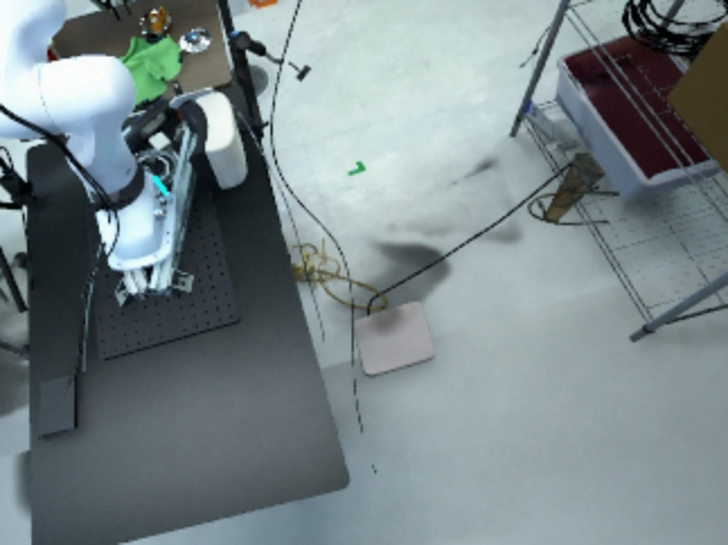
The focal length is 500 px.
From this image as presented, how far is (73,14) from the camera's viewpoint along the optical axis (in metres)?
2.537

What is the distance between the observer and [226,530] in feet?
4.889

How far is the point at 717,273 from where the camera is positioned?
1.863 meters

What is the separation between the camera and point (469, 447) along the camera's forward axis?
161.6cm

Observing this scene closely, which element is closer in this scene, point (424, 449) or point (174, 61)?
point (174, 61)

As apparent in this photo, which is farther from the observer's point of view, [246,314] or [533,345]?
[533,345]

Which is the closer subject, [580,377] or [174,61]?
[174,61]

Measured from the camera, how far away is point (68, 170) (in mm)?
1171

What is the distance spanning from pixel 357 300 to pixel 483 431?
57.7cm

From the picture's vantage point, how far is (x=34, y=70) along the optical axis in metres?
0.702

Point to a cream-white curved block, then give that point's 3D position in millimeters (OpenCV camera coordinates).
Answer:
[203, 113], at (-347, -348, 1061)

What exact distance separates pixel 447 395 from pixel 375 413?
236mm

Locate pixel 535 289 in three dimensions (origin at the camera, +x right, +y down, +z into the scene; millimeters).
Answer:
(560, 58, 1839)

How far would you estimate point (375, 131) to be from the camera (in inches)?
84.26

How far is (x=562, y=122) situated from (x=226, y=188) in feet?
4.924

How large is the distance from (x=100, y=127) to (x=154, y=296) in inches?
15.25

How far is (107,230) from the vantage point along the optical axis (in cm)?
94.0

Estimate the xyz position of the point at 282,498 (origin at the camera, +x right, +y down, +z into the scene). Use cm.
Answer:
(-14.3, 40.1, 87.1)
